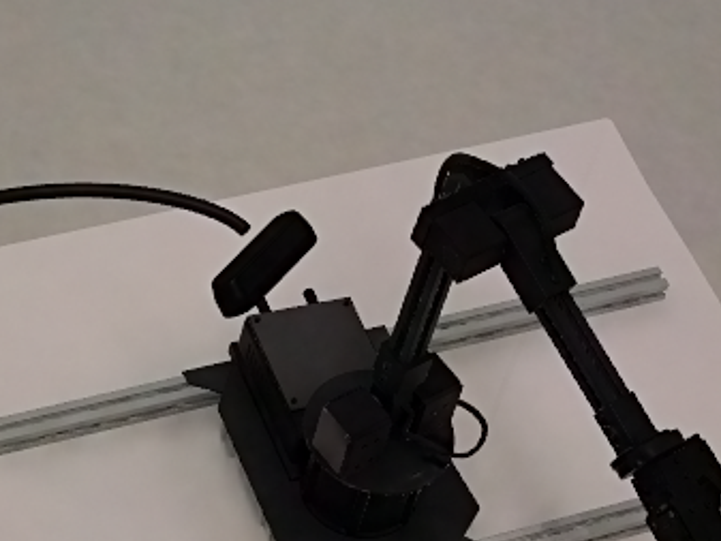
Okay, the surface at <302, 358> versus the surface at <687, 475>: which one's closer to the camera?
Answer:
surface at <687, 475>
If I'm looking through this camera, how far away is the surface at <262, 452> in m? Leave out the unit.
Answer:
2.6
Estimate the camera's range to the surface at <170, 268>. Answer in m. Leave out the unit.
Answer:
2.7
In this photo, does the surface at <392, 266> lie less than 1.3 m from the point the shot was taken from?
Answer:
nope
Depth estimate for the surface at <360, 315>, please. Answer in m. Leave out the unit.
Answer:
2.7
Tell me the distance from the viewpoint to the surface at <135, 471>. Answer in m. Leave out the unit.
Answer:
2.6
